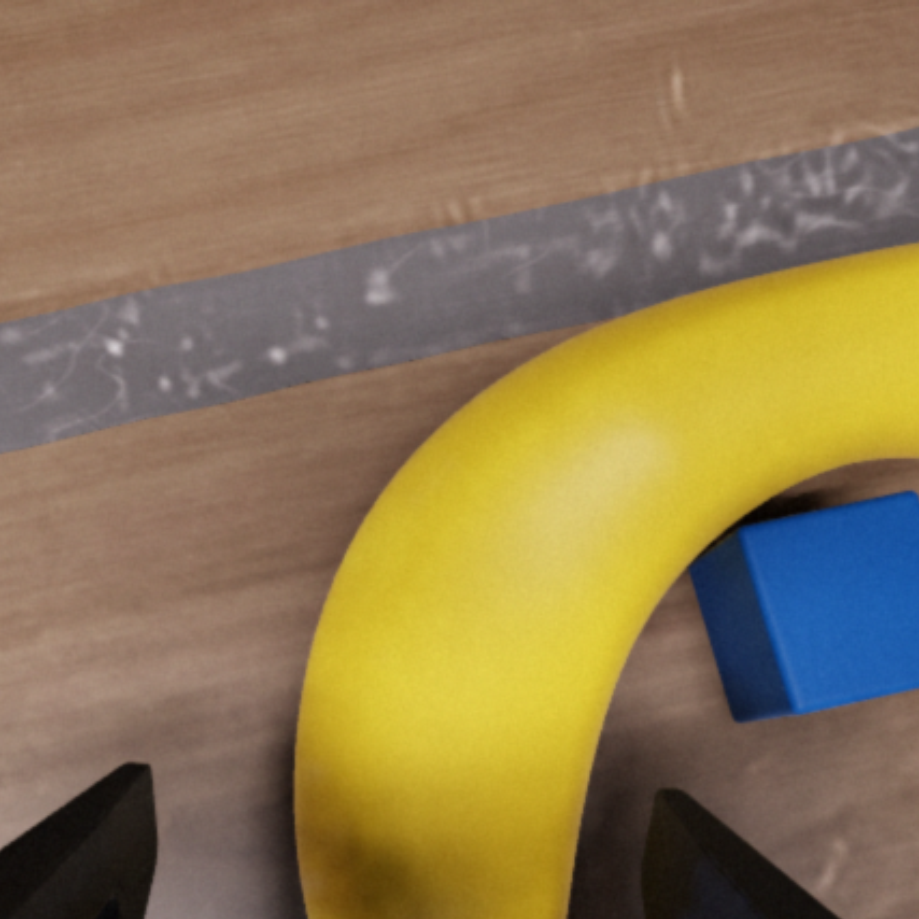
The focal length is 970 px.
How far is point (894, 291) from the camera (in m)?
0.125
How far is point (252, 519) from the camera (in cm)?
15.5
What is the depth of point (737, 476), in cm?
12.3
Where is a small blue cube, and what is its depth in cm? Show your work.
Position in the image: (808, 635)
Edge pixels: (810, 512), (853, 703)
Span in pixels = √((853 − 810)² + (703 − 512)²) = 196 px
Physical span ≈ 2.5 cm
Depth = focal length × physical span / span in pixels = 970 × 2.5 / 196 = 12.4 cm
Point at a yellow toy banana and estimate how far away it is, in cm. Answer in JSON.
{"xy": [717, 403], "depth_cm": 12.1}
